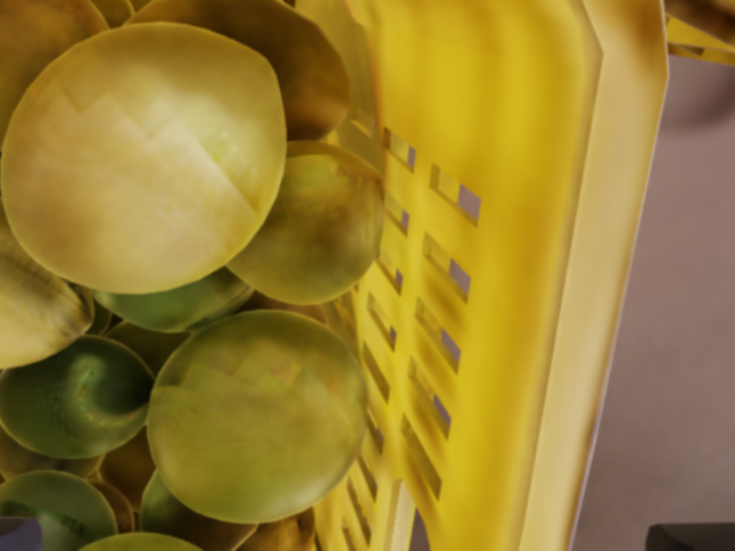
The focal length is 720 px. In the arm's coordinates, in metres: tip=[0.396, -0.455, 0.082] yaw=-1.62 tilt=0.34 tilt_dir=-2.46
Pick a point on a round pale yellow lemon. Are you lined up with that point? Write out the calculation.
Round pale yellow lemon: pixel (100, 155)
Going straight down, the gripper lands at: (261, 268)
Offset right in the picture ~ -0.031 m
Offset up in the picture ~ 0.038 m
Picture right, in the arm's axes = (cos(yaw), sin(yaw)) = (cos(-1.62), sin(-1.62)) = (-0.049, -0.999)
Picture up, in the arm's axes = (-sin(yaw), cos(yaw)) = (0.999, -0.049)
Move = offset right * picture right + offset up * picture up = -0.031 * (-0.049, -0.999) + 0.038 * (0.999, -0.049) = (0.039, 0.029) m
Goal = tip + move = (0.396, -0.455) + (0.039, 0.029) = (0.435, -0.426) m
Length of the move = sqrt(0.039**2 + 0.029**2) = 0.049 m
Lined up (within 0.02 m)? 0.049 >= 0.02, so no
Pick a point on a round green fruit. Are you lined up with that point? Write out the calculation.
Round green fruit: pixel (296, 422)
Going straight down, the gripper lands at: (261, 268)
Offset right in the picture ~ 0.006 m
Offset up in the picture ~ -0.040 m
Picture right, in the arm's axes = (cos(yaw), sin(yaw)) = (cos(-1.62), sin(-1.62)) = (-0.049, -0.999)
Picture up, in the arm's axes = (-sin(yaw), cos(yaw)) = (0.999, -0.049)
Move = offset right * picture right + offset up * picture up = 0.006 * (-0.049, -0.999) + (-0.040) * (0.999, -0.049) = (-0.040, -0.004) m
Goal = tip + move = (0.396, -0.455) + (-0.040, -0.004) = (0.356, -0.459) m
Length of the move = sqrt((-0.040)**2 + (-0.004)**2) = 0.040 m
Lined up (within 0.02 m)? 0.040 >= 0.02, so no
